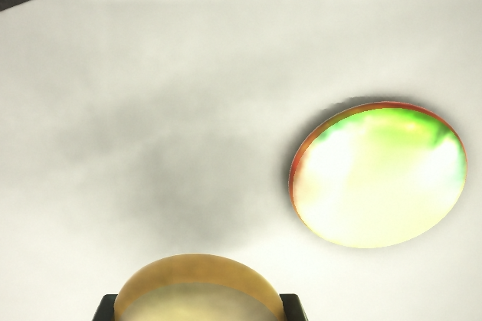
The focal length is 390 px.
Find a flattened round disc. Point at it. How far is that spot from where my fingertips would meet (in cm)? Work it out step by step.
Where the fingertips would meet: pixel (202, 308), depth ≈ 15.3 cm
Flattened round disc: pixel (414, 174), depth ≈ 16.2 cm
Ahead = object depth - fingertip depth = 16.2 - 15.3 = 0.9 cm
Right of the fingertips ≈ 8.7 cm
Down from the fingertips ≈ -5.2 cm
Straight-line distance = √(ahead² + right² + down²) = √(0.9² + 8.7² + (-5.2)²) = 10.2 cm
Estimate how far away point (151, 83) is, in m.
0.15
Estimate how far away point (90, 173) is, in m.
0.17
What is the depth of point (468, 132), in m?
0.16
